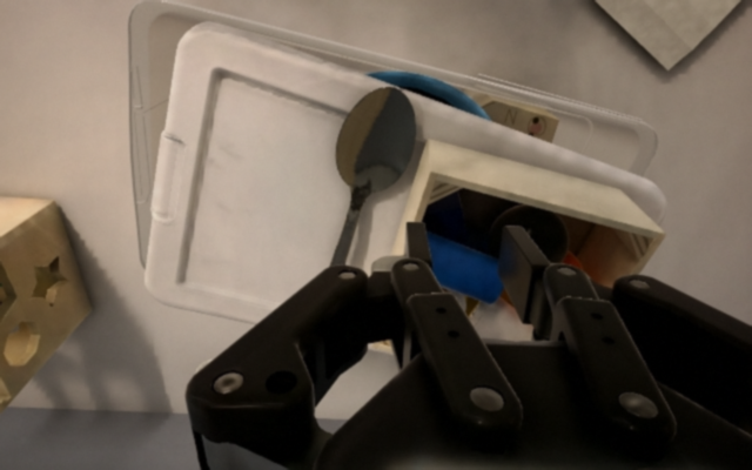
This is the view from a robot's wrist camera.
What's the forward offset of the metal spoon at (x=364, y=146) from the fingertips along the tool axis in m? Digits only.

0.12

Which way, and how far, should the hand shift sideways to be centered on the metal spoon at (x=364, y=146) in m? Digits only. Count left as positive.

0.04

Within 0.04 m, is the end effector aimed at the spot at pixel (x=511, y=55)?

no

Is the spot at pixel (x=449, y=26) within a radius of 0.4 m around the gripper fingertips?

yes

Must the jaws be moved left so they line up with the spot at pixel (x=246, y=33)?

yes

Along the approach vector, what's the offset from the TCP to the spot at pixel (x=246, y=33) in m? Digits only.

0.12

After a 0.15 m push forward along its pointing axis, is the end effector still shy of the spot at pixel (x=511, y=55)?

yes

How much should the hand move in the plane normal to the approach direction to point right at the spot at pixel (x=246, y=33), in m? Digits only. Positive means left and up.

0.12, 0.08

